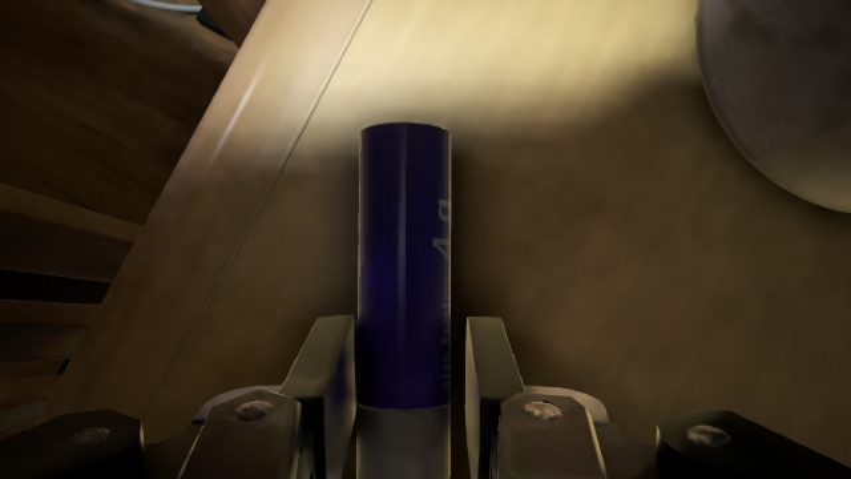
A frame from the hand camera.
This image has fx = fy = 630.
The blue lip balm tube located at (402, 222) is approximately seventeen millimetres in width.
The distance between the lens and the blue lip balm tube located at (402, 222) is one hundred thirteen millimetres.
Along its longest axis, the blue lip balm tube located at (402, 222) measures forty-six millimetres.
